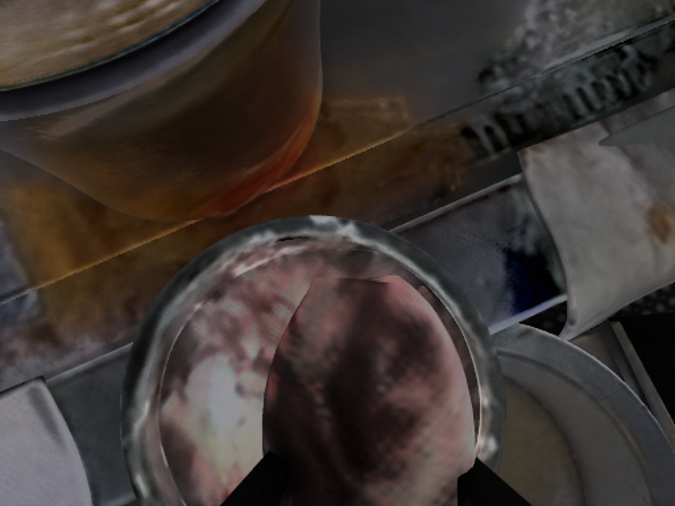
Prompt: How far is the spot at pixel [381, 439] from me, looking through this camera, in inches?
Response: The camera is 3.6 inches from the spot at pixel [381, 439].

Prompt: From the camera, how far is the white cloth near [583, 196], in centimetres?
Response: I'd say 29.2 centimetres.

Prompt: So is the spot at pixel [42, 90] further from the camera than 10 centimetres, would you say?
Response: Yes

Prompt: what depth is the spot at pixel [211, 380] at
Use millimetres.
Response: It's 235 millimetres away.

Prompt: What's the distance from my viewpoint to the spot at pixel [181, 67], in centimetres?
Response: That's 16.7 centimetres.

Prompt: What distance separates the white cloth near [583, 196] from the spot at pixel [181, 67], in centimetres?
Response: My estimate is 22.7 centimetres.

